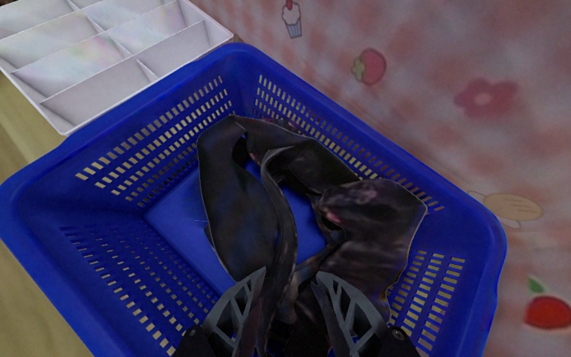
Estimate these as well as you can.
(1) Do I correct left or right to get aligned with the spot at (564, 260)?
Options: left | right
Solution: right
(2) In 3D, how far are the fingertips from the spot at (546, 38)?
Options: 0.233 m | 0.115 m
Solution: 0.233 m
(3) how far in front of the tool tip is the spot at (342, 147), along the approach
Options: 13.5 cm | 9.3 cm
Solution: 9.3 cm
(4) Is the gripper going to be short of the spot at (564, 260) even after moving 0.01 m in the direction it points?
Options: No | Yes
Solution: Yes
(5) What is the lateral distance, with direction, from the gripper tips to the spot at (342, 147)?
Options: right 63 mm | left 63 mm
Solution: right 63 mm
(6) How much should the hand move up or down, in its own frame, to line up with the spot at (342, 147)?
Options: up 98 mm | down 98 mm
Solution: up 98 mm
